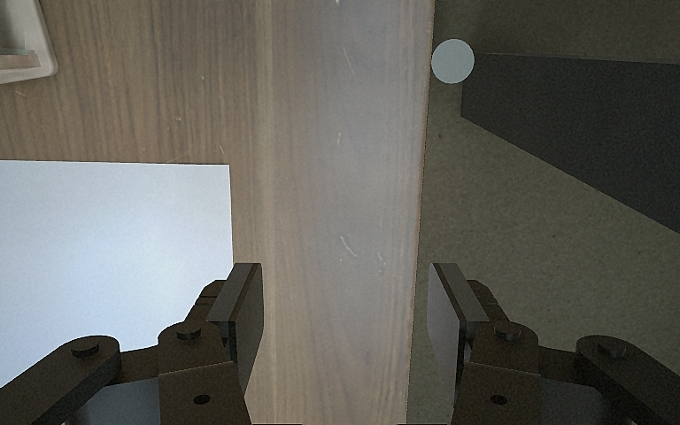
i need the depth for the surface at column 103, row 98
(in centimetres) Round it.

approx. 38 centimetres

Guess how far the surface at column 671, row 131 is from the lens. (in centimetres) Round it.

approx. 48 centimetres

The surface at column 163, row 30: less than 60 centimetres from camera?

yes

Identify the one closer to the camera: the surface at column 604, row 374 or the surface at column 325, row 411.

the surface at column 604, row 374

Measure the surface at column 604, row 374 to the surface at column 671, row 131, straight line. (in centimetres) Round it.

approx. 47 centimetres

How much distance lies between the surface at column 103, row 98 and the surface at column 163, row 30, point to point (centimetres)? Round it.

approx. 6 centimetres

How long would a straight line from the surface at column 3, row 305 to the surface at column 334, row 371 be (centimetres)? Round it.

approx. 26 centimetres

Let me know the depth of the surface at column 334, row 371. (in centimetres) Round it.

approx. 45 centimetres

